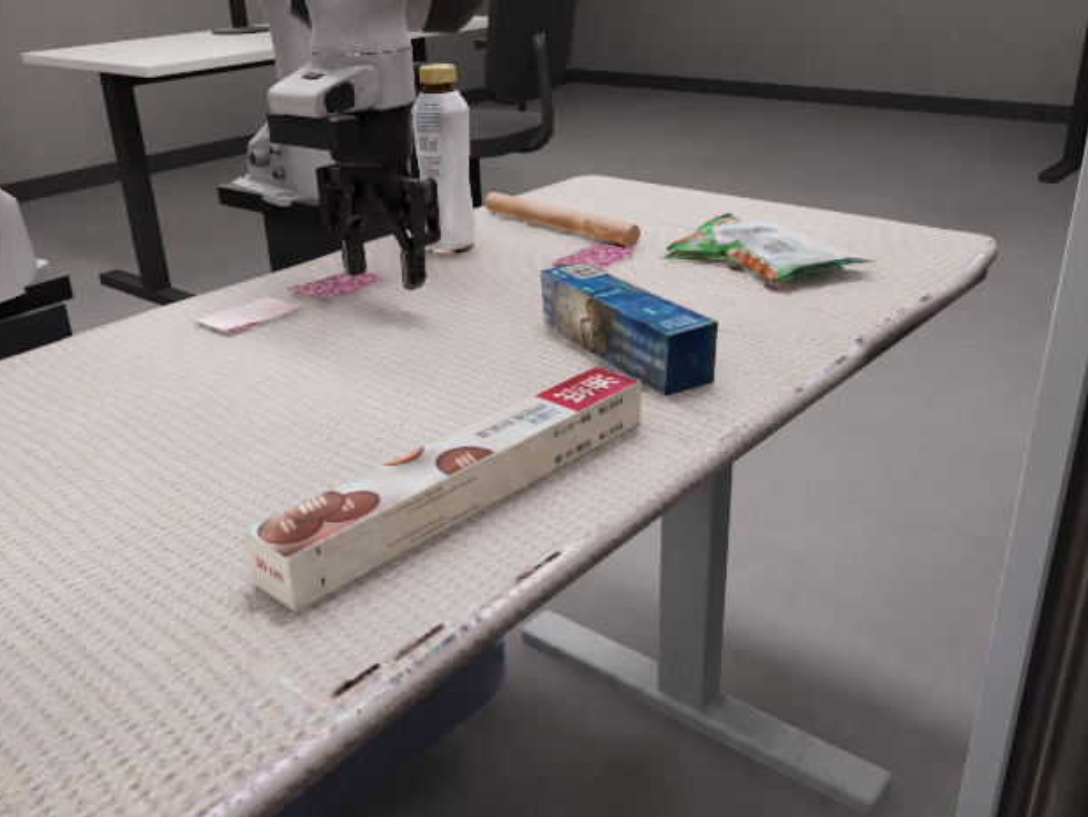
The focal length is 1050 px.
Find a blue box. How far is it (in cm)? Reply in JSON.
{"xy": [611, 311], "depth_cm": 85.6}
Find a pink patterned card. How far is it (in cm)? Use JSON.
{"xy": [258, 311], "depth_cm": 102.5}
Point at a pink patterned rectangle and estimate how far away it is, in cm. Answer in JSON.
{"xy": [362, 281], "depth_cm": 109.6}
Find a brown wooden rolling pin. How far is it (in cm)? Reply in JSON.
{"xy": [586, 223], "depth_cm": 120.9}
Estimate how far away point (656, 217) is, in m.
1.29
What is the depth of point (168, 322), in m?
1.01
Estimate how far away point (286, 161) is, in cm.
134.7
